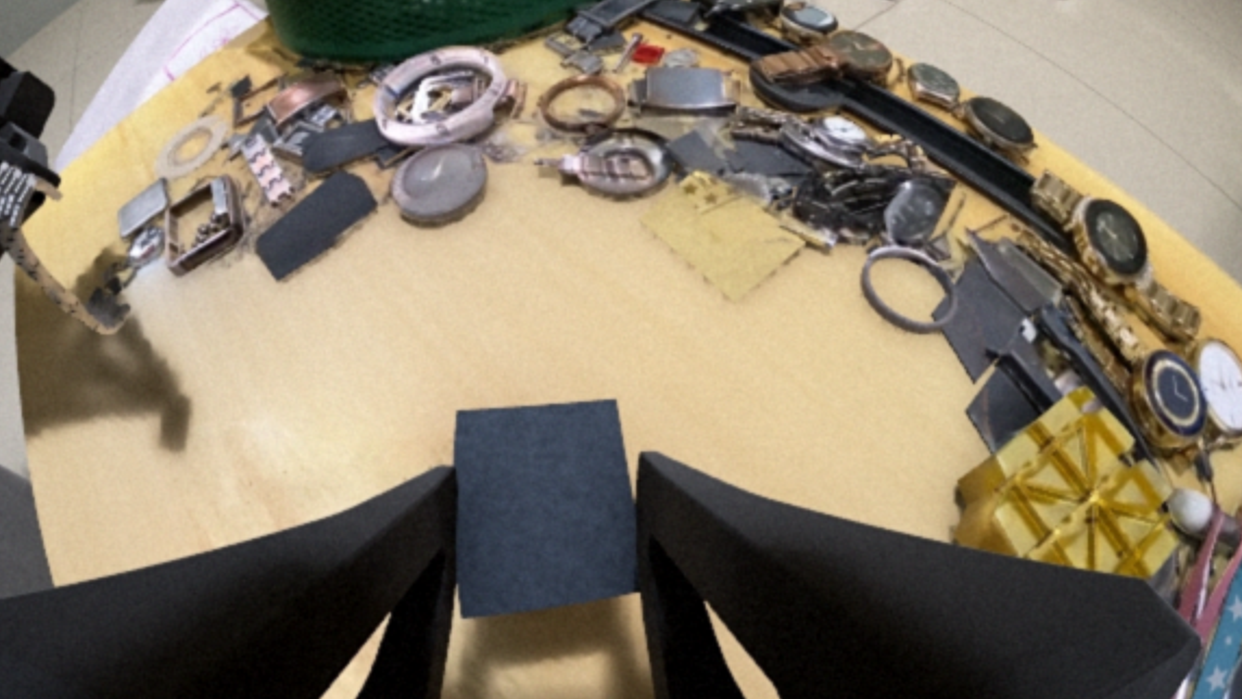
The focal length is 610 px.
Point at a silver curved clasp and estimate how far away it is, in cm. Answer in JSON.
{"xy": [691, 92], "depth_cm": 24.1}
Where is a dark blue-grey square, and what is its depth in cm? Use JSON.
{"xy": [567, 524], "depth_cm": 9.1}
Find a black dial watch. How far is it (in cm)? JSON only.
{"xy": [982, 116], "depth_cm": 21.2}
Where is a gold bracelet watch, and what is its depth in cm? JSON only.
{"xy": [1097, 248], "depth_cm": 15.7}
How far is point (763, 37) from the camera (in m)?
0.262
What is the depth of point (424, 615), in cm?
7.3
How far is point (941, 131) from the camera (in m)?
0.215
